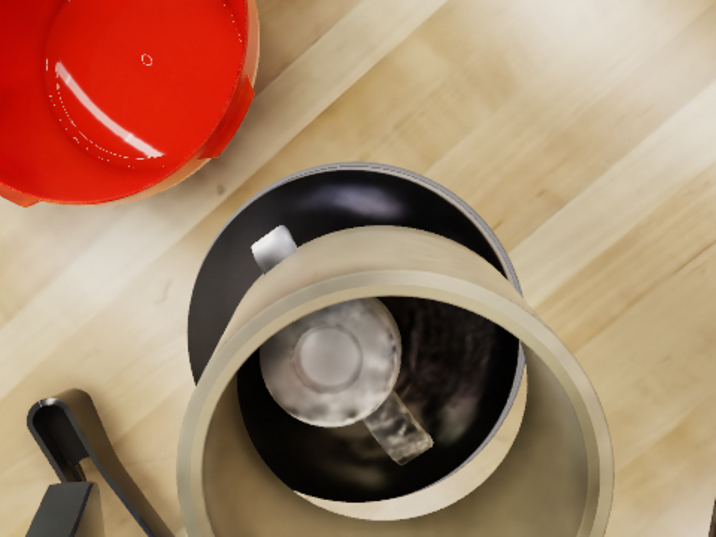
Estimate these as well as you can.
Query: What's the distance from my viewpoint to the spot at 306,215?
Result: The camera is 177 millimeters from the spot at 306,215.
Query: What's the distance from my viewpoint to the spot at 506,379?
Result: The camera is 179 millimeters from the spot at 506,379.
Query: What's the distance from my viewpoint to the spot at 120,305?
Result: The camera is 431 millimeters from the spot at 120,305.
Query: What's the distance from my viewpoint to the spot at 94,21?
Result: The camera is 421 millimeters from the spot at 94,21.
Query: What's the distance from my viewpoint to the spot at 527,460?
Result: The camera is 168 millimeters from the spot at 527,460.
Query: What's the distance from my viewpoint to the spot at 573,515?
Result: The camera is 139 millimeters from the spot at 573,515.
